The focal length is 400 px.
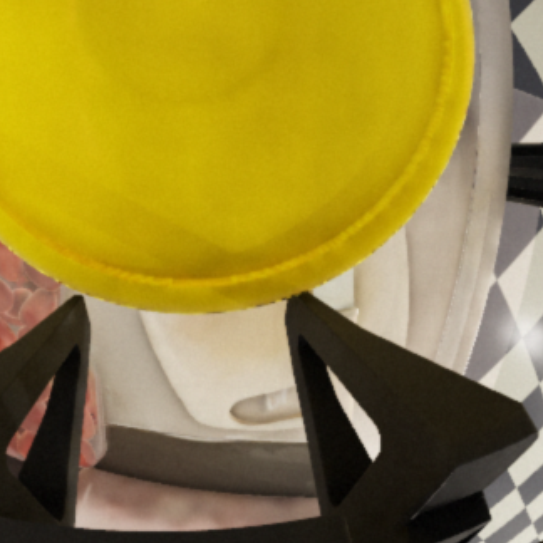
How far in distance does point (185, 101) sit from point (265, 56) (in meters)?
0.024

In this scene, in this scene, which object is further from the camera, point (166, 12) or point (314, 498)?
point (314, 498)

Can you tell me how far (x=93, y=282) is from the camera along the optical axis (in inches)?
3.87

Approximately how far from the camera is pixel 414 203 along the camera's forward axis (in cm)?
10.3

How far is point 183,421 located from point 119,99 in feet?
1.074

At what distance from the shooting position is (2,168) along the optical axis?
8.8cm

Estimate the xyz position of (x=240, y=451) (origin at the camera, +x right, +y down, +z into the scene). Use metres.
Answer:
(-0.024, 0.179, 0.368)

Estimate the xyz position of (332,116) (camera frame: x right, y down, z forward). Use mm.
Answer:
(17, -39, 96)

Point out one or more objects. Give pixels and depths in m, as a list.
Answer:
- yellow lid [171, 138]: 0.093 m

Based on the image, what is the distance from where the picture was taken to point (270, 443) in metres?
0.370

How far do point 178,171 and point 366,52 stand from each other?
5.9 centimetres

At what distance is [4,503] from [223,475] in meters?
0.368

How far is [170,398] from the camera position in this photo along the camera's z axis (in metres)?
0.345

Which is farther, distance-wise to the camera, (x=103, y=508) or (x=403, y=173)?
(x=103, y=508)

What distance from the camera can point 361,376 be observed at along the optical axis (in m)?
0.073

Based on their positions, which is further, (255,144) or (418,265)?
(418,265)

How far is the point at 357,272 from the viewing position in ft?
1.072

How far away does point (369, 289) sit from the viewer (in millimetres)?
332
